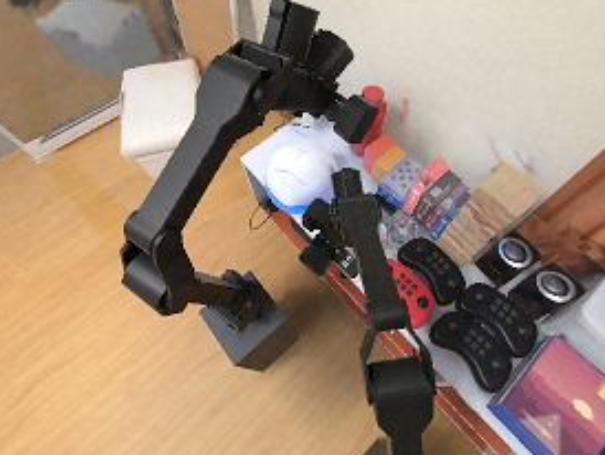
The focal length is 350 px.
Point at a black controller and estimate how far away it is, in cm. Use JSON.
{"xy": [420, 257], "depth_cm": 76.3}
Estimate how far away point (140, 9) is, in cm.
132.7
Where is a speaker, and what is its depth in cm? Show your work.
Location: (537, 301)
Opposite edges: (522, 309), (591, 259)
Size in pixels = √((591 − 522)² + (309 − 259)²) = 85 px
Physical size ≈ 16.4 cm
Distance from the camera = focal length × physical size ÷ size in pixels = 350 × 16.4 ÷ 85 = 67.5 cm
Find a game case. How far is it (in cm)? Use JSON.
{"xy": [588, 416], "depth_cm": 57.1}
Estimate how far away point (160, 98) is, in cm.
124.4
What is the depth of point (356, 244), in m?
0.52
